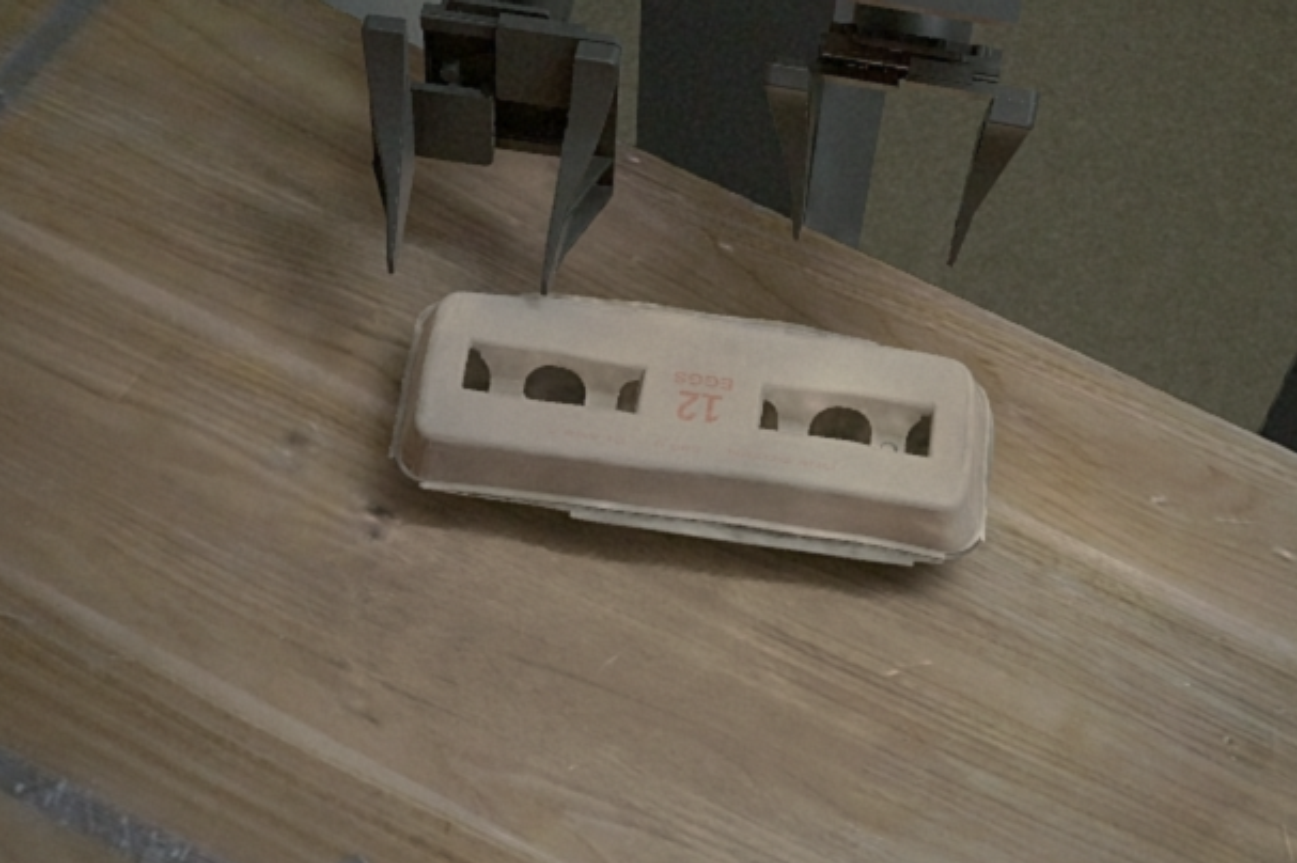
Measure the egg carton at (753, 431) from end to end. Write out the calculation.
Real size ≈ 29.3 cm
Endpoints: (402, 381), (991, 465)
Apparent size = √((991 - 402)² + (465 - 381)²) = 595 px
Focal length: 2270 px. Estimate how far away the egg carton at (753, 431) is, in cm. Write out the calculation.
Distance = focal length × real size / apparent size = 2270 × 29.3 / 595 = 111.8 cm
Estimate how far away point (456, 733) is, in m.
1.092
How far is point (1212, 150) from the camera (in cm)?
244.5
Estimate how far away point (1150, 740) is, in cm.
111.7
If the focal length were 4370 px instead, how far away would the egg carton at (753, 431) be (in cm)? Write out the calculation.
Distance = focal length × real size / apparent size = 4370 × 29.3 / 595 = 215.2 cm
